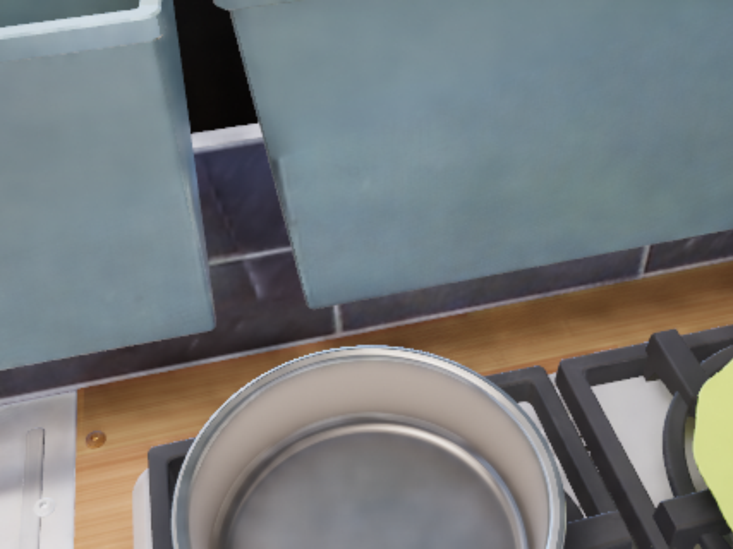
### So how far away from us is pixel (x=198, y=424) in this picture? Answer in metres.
0.306 m

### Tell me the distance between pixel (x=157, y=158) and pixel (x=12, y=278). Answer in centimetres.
5.8 cm

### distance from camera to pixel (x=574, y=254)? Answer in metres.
0.292 m

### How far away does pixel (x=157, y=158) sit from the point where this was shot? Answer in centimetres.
22.0 cm

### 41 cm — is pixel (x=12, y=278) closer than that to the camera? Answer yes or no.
yes

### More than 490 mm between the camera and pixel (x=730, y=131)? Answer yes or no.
no

